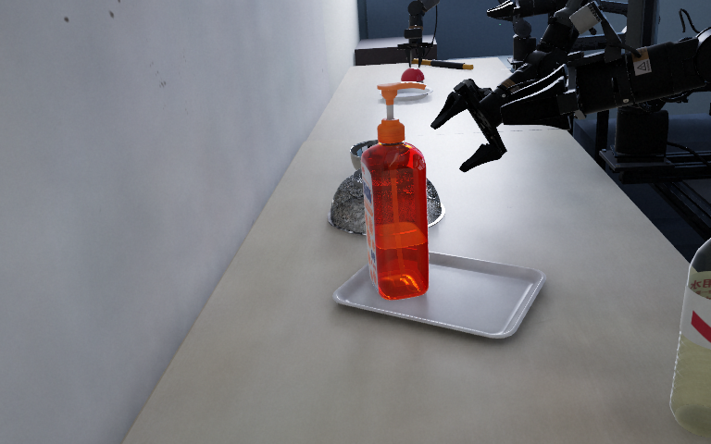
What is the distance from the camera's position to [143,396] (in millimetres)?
691

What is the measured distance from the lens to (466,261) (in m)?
0.93

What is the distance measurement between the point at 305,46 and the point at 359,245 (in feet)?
3.05

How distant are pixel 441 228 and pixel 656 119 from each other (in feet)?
1.64

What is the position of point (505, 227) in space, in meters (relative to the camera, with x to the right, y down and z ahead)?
(0.258, 0.009, 1.065)

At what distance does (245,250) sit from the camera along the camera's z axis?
1.05 meters

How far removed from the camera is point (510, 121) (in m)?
0.71

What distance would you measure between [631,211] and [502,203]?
8.78 inches

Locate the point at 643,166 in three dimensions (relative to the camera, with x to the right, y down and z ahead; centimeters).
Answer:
(56.4, -11.0, 121.6)

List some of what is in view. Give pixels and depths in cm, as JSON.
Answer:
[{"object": "orange soap bottle", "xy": [406, 191], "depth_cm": 78.8}, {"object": "silver mesh strainer bowl", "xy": [350, 181], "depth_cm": 113.4}, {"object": "white tray", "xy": [498, 290], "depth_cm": 85.8}]

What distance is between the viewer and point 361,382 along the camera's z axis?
696mm

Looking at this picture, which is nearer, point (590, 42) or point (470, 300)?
point (470, 300)

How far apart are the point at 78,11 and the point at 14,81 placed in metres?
0.13

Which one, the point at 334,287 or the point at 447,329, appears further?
the point at 334,287

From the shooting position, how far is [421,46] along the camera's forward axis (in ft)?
8.30

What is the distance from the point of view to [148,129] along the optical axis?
727mm

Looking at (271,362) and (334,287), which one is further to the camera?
(334,287)

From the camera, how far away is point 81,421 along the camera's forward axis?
56.5cm
